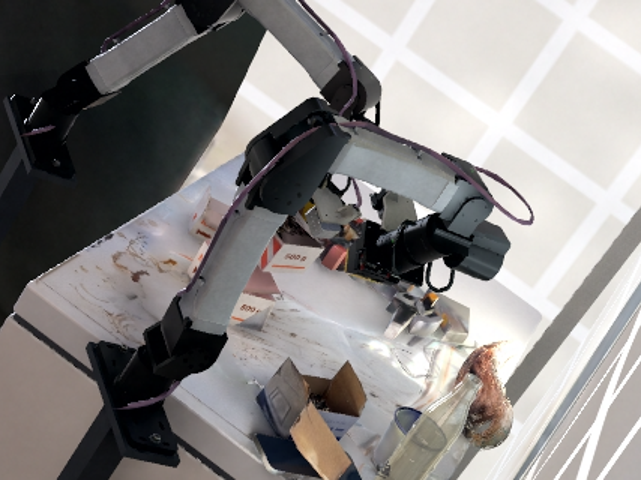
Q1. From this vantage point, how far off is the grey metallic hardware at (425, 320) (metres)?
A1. 2.79 meters

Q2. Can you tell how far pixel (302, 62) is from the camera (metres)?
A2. 2.39 meters

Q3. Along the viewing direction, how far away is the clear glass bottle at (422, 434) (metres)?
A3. 2.20 meters

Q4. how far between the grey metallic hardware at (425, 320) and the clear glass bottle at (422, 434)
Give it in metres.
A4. 0.61 meters

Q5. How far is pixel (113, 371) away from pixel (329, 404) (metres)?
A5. 0.37 meters

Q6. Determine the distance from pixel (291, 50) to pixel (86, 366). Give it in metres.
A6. 0.54 meters

